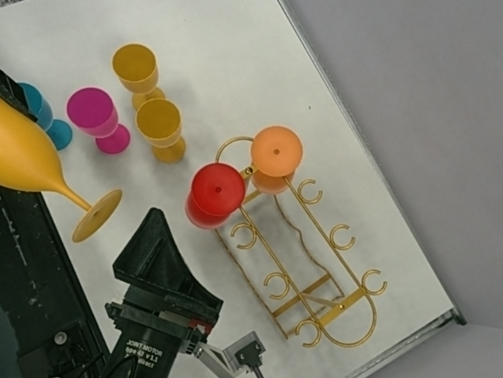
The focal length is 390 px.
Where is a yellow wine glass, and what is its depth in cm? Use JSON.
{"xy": [17, 164], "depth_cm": 41.1}
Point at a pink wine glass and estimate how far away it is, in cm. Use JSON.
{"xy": [94, 111], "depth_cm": 80.0}
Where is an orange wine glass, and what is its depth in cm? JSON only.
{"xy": [272, 150], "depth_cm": 57.0}
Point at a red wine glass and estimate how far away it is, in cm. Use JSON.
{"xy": [208, 206], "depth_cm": 53.8}
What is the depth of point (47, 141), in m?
0.439
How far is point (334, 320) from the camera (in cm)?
86.0
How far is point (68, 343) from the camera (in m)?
0.762
